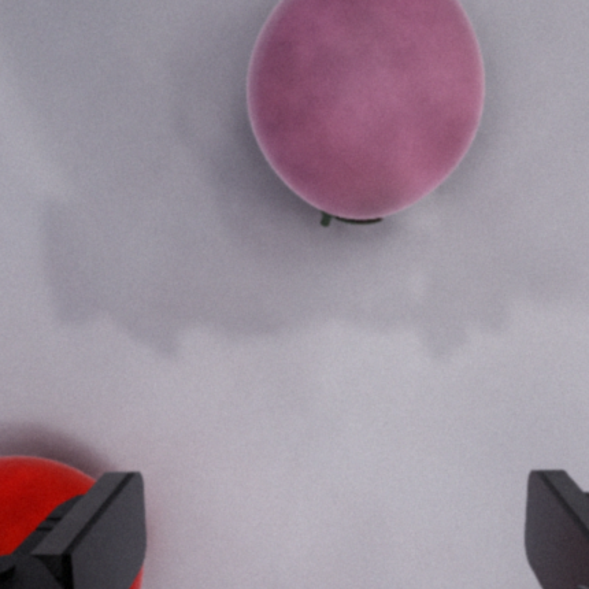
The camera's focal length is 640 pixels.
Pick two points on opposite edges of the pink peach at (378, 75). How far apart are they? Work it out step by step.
True size: about 6.0 cm
Endpoints: (267, 159), (464, 11)
Size in pixels = sqrt((464 - 267)^2 + (159 - 11)^2) = 246 px
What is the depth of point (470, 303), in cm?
22.0
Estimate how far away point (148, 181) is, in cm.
20.7
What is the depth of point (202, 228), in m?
0.211
